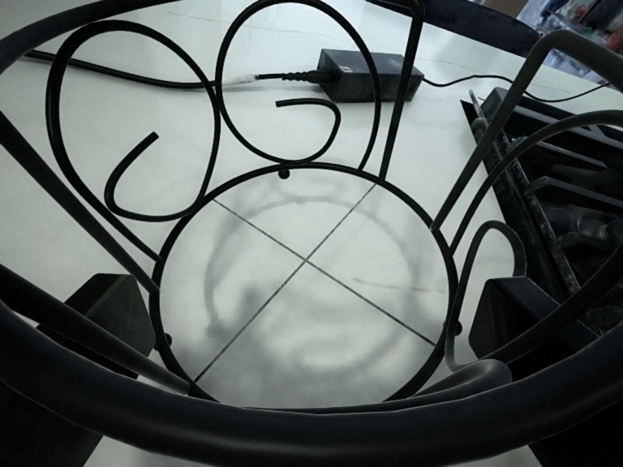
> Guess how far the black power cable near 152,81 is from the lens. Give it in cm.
23.5 cm.
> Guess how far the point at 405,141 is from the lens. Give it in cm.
28.4 cm.
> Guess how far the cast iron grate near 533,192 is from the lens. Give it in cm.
24.6 cm.
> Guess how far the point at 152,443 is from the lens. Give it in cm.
1.8 cm.
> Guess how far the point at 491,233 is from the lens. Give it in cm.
23.0 cm.
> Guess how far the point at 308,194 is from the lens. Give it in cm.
20.7 cm.
